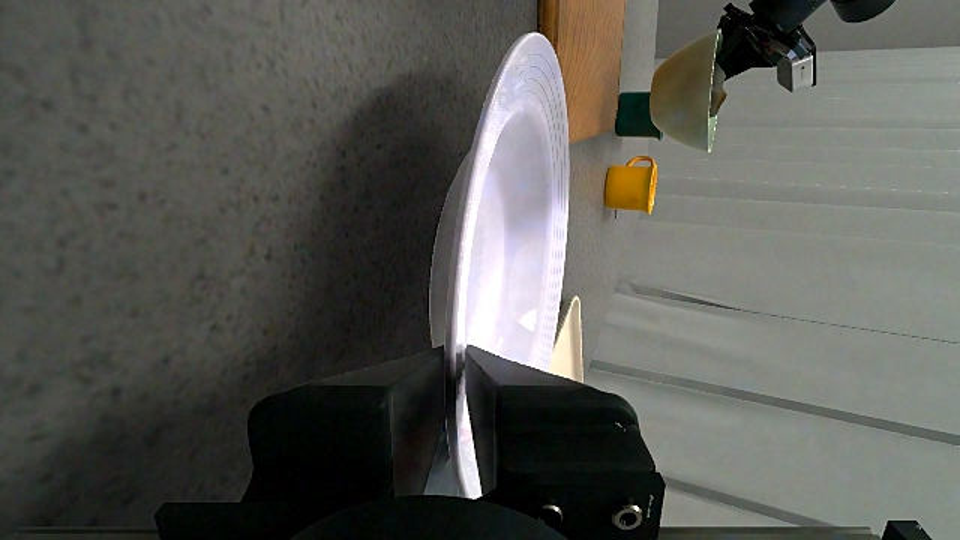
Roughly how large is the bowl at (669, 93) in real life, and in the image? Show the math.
True size ≈ 10.7 cm
Edges: (680, 143), (687, 43)
Size in pixels = sqrt((687 - 680)^2 + (143 - 43)^2) = 100 px
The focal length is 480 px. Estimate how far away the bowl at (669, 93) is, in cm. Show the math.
Distance from the camera = focal length * true size / size in pixels = 480 * 10.7 / 100 = 51.4 cm
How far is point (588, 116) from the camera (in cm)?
53.0
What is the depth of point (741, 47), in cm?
56.1
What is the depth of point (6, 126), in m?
0.106
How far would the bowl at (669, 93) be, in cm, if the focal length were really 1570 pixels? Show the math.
Distance from the camera = focal length * true size / size in pixels = 1570 * 10.7 / 100 = 168.0 cm
